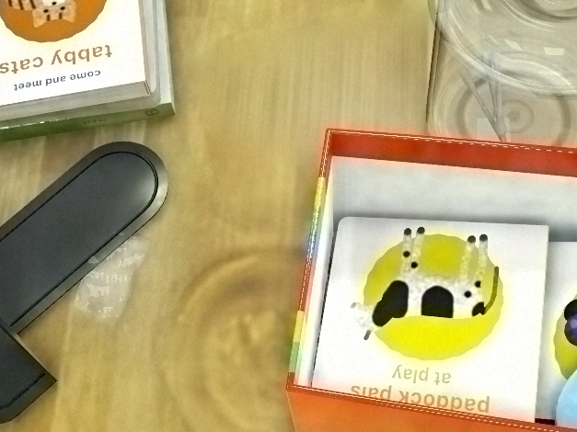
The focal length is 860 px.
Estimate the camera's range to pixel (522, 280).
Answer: I'd estimate 36.4 cm.
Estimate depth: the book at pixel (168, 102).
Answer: It's roughly 44.4 cm from the lens.
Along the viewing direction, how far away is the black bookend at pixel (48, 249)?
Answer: The depth is 42.3 cm.
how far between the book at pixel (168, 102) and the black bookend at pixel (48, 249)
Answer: I'd say 9.7 cm.
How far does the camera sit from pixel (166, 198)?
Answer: Around 43.5 cm.
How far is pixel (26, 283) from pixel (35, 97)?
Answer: They're about 9.1 cm apart.
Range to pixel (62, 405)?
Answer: I'd estimate 39.0 cm.
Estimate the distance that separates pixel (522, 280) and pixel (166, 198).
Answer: My estimate is 17.8 cm.
